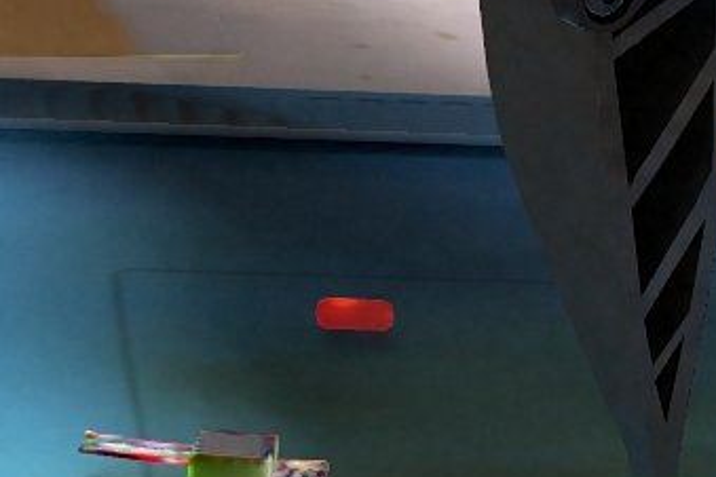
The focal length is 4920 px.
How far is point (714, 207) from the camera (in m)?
0.506
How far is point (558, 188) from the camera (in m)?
0.509
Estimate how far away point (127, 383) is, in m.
0.607
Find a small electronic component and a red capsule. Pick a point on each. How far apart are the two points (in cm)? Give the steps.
Small electronic component: at (218, 450), depth ≈ 56.7 cm
Red capsule: at (381, 309), depth ≈ 63.0 cm
Offset across the image ≈ 2.3 cm
Depth offset = 63.0 - 56.7 = 6.3 cm
Straight-line distance = √(offset across the image² + depth offset²) = √(2.3² + 6.3²) = 6.7 cm
